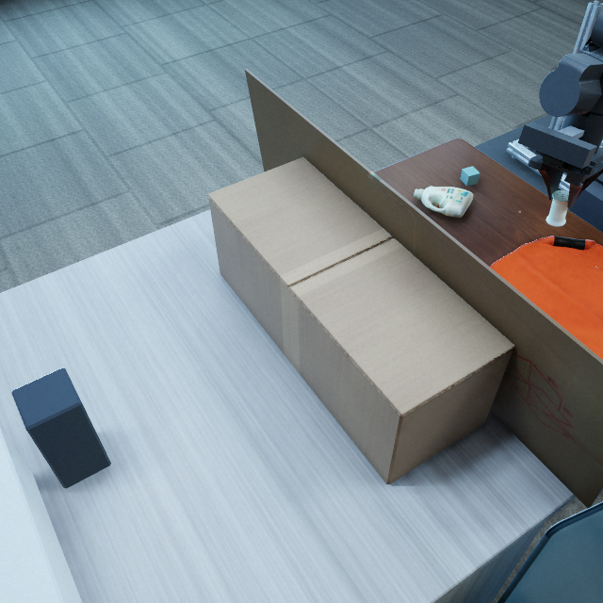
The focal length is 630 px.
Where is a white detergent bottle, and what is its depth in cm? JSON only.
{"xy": [455, 201], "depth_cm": 105.5}
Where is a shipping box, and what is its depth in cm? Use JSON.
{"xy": [417, 389], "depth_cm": 74.9}
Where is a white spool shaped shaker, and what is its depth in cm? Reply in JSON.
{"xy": [562, 198], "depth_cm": 94.8}
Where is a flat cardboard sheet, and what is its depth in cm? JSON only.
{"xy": [536, 398], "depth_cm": 81.1}
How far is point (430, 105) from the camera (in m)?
2.745
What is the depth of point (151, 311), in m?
1.084
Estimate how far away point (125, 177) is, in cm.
242.2
